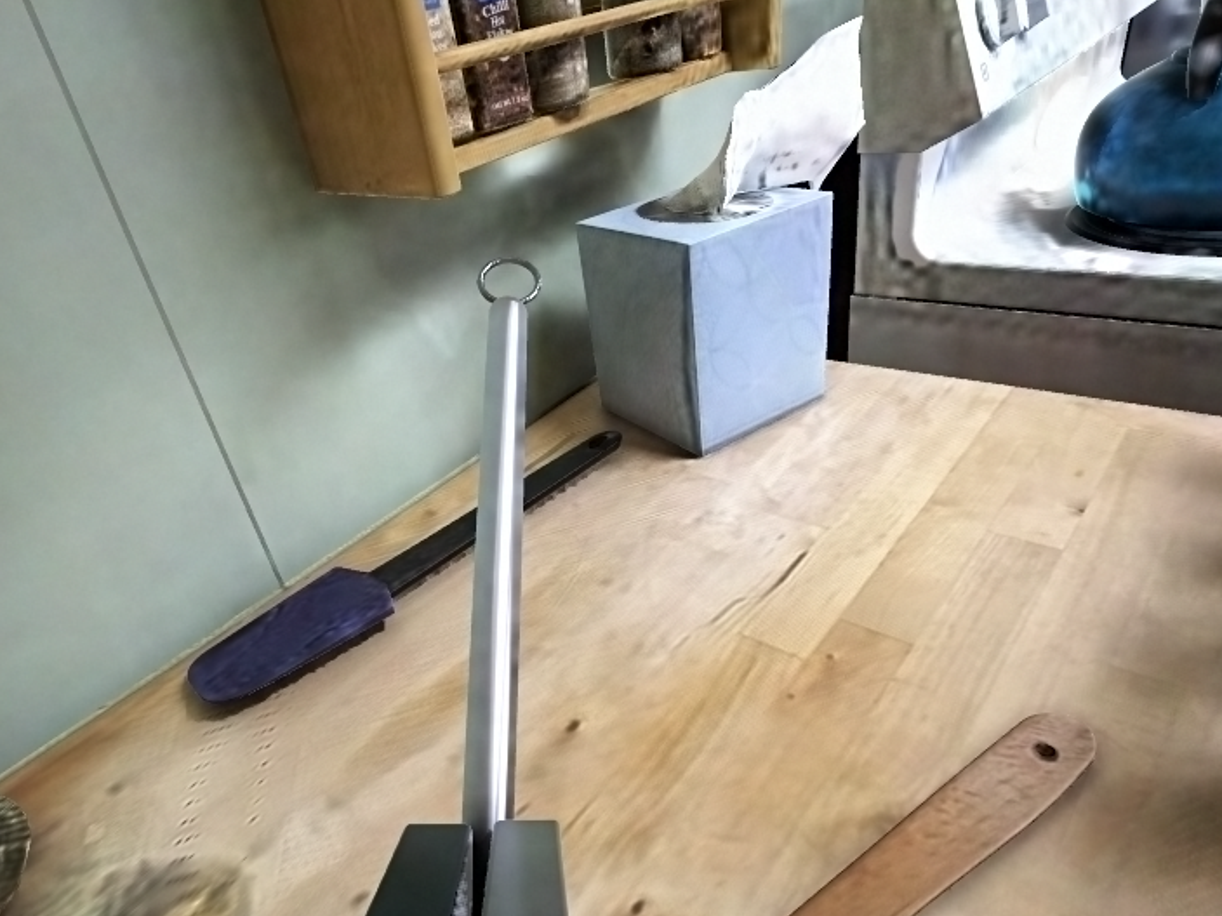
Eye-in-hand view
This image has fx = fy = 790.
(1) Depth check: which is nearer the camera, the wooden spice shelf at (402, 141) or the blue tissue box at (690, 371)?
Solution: wooden spice shelf
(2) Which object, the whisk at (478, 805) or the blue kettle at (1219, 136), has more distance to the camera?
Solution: blue kettle
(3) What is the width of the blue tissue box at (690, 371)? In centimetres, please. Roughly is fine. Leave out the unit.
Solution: 15
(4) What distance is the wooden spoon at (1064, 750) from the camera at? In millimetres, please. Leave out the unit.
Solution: 281
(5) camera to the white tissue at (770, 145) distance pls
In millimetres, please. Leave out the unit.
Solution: 481
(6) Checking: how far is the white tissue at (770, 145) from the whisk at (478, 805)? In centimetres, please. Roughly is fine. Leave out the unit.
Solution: 49
